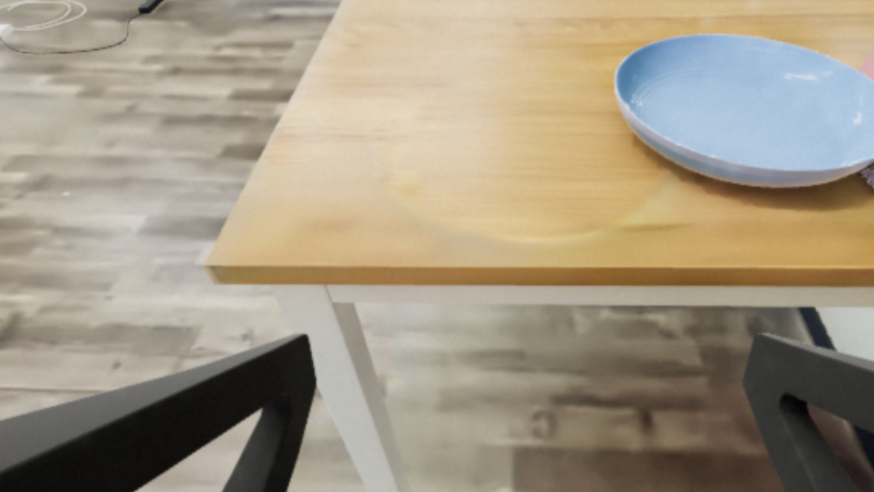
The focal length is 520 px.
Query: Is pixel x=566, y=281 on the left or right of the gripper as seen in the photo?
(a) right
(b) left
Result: a
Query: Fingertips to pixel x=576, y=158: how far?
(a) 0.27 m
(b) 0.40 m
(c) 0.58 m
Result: b
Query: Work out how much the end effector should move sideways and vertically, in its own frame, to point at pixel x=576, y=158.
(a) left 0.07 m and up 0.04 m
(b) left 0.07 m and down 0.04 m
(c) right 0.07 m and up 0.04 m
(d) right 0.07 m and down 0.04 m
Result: d
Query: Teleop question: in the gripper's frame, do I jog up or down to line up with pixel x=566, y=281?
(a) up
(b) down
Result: b
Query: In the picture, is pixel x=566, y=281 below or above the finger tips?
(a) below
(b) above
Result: b
